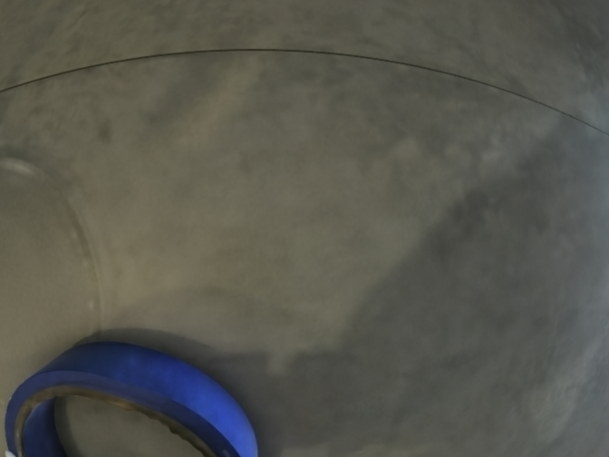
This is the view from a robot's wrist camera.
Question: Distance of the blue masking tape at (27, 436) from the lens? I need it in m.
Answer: I'd estimate 0.070 metres.

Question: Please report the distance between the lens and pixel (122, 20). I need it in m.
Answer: The camera is 0.091 metres from pixel (122, 20).

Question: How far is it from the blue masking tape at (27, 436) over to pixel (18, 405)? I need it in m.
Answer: approx 0.017 metres

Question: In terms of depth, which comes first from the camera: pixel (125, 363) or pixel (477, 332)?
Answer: The nearer one is pixel (125, 363).

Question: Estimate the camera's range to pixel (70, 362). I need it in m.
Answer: It's 0.074 metres away.

